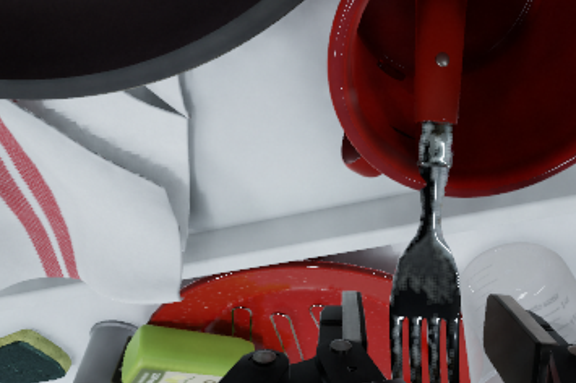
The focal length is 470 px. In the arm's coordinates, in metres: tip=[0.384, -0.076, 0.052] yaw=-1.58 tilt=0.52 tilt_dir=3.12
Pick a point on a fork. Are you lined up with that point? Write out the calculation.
Fork: pixel (442, 23)
Going straight down, the gripper lands at: (394, 145)
Gap right in the picture ≈ 0.003 m
Gap up in the picture ≈ 0.080 m
Picture right, in the arm's axes = (cos(yaw), sin(yaw)) = (cos(-1.58), sin(-1.58)) = (-0.009, -1.000)
Picture up, in the arm's axes = (-sin(yaw), cos(yaw)) = (1.000, -0.009)
Move = gap right × picture right + gap up × picture up = 0.003 × (-0.009, -1.000) + 0.080 × (1.000, -0.009) = (0.080, -0.004) m
New position = tip + move = (0.384, -0.076) + (0.080, -0.004) = (0.464, -0.080) m
Distance to move = √(0.080² + (-0.004)²) = 0.080 m
Lined up (within 0.02 m)? 0.080 ≥ 0.02, so no
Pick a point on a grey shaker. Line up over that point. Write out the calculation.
Grey shaker: pixel (106, 348)
Going straight down, the gripper lands at: (394, 145)
Gap right in the picture ≈ -0.193 m
Gap up in the picture ≈ -0.174 m
Picture right, in the arm's axes = (cos(yaw), sin(yaw)) = (cos(-1.58), sin(-1.58)) = (-0.009, -1.000)
Picture up, in the arm's axes = (-sin(yaw), cos(yaw)) = (1.000, -0.009)
Move = gap right × picture right + gap up × picture up = -0.193 × (-0.009, -1.000) + (-0.174) × (1.000, -0.009) = (-0.172, 0.195) m
New position = tip + move = (0.384, -0.076) + (-0.172, 0.195) = (0.212, 0.119) m
Distance to move = √((-0.172)² + 0.195²) = 0.260 m
Lined up to begin with (within 0.02 m)? 0.260 ≥ 0.02, so no
